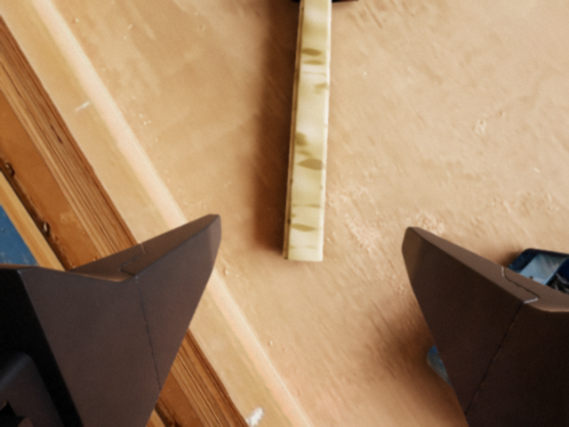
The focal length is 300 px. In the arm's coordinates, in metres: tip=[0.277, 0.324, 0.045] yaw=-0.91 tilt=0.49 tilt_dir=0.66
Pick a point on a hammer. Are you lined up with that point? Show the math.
Hammer: pixel (310, 202)
Going straight down, the gripper lands at: (303, 230)
Gap right in the image: about 0.004 m
Gap up in the image: about 0.018 m
Image right, in the arm's axes = (cos(yaw), sin(yaw)) = (cos(-0.91), sin(-0.91)) = (0.614, -0.790)
Image up, in the arm's axes = (-sin(yaw), cos(yaw)) = (0.790, 0.614)
Move = gap right * image right + gap up * image up = 0.004 * (0.614, -0.790) + 0.018 * (0.790, 0.614) = (0.017, 0.008) m
Goal = tip + move = (0.277, 0.324) + (0.017, 0.008) = (0.294, 0.332) m
Distance to move = sqrt(0.017^2 + 0.008^2) = 0.019 m
Lined up (within 0.02 m)? 0.019 < 0.02, so yes
